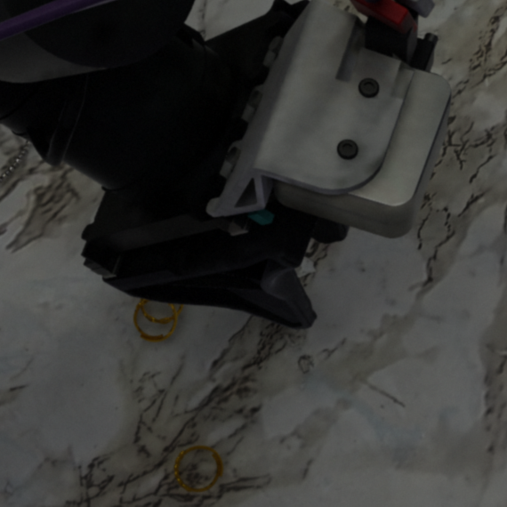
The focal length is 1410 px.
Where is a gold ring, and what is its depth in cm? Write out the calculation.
Location: (187, 486)
Endpoints: (173, 468), (223, 468)
Size in the image = 223 - 173 = 50 px
Physical size ~ 2.0 cm
Depth = focal length * physical size / size in the image = 1410 * 2.0 / 50 = 56.4 cm
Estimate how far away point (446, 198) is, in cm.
60.7
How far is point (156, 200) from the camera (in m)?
0.453
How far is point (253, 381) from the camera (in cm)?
58.7
